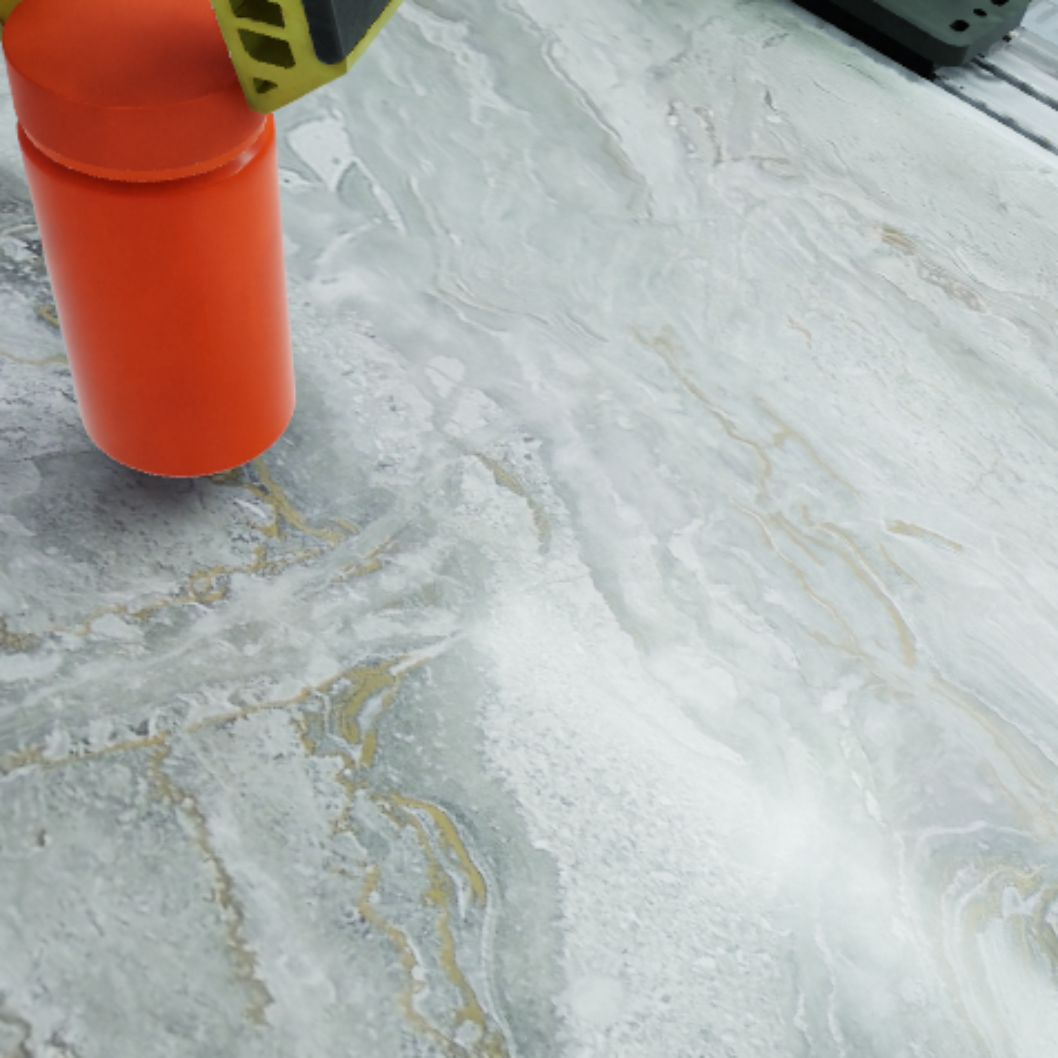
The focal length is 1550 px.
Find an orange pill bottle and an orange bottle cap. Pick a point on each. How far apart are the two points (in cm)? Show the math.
Orange pill bottle: at (174, 403), depth ≈ 36.1 cm
Orange bottle cap: at (134, 83), depth ≈ 30.6 cm
Offset across the image ≈ 6.0 cm
Depth offset = 36.1 - 30.6 = 5.5 cm
Straight-line distance = √(offset across the image² + depth offset²) = √(6.0² + 5.5²) = 8.1 cm
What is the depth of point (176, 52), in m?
0.314
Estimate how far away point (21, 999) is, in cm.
31.0
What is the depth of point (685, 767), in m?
0.382
